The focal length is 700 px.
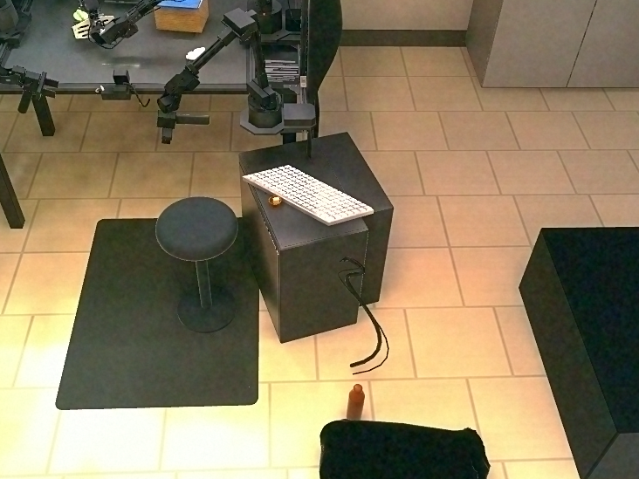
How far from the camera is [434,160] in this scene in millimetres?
3283

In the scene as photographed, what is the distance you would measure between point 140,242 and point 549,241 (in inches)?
62.49

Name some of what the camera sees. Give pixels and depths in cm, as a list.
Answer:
- block [192, 24]: 252.6 cm
- orange bottle [357, 395]: 221.6 cm
- keyboard [289, 191]: 231.6 cm

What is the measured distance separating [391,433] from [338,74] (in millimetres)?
2191

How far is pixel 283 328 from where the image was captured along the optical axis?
2.469 metres

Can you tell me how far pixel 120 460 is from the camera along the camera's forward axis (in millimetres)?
2211

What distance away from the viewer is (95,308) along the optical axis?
2.616 m

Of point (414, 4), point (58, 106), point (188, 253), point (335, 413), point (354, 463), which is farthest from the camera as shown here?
point (414, 4)

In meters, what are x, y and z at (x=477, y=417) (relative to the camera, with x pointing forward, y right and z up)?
(2.366, 0.533, -0.600)

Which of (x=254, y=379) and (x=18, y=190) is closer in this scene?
(x=254, y=379)

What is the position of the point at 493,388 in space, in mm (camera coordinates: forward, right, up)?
(2446, 606, -520)

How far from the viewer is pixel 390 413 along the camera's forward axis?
2.362 meters

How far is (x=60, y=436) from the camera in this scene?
7.408 ft

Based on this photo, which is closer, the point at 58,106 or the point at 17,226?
the point at 17,226

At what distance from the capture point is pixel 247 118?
7.102ft

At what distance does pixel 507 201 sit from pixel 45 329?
1975 millimetres

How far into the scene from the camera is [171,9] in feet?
8.166

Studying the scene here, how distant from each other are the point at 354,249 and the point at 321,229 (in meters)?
0.136
